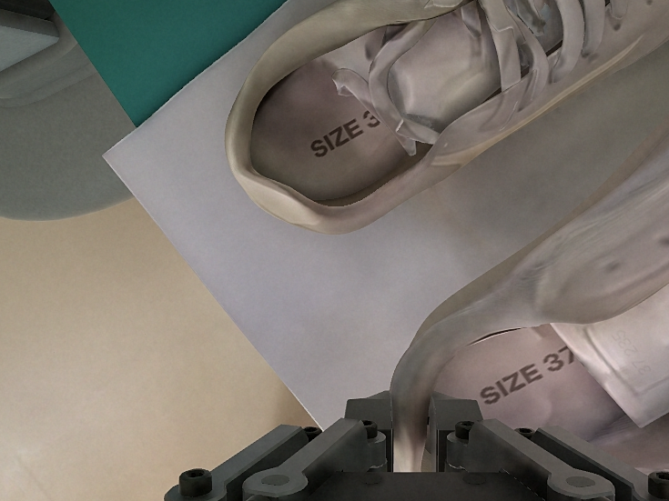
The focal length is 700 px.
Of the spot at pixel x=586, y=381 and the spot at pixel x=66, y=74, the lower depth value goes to the spot at pixel x=586, y=381.
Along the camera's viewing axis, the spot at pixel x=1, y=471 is one hundred thirty-seven centimetres out.
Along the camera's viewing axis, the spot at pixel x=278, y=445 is fourteen centimetres out.
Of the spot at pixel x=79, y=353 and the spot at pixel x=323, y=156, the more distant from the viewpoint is the spot at pixel x=79, y=353.
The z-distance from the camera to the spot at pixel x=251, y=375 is one hundred twenty-two centimetres.
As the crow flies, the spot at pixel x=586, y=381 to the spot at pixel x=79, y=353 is one hundred eighteen centimetres.
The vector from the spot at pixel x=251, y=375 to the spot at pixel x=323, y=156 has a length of ninety-five centimetres.
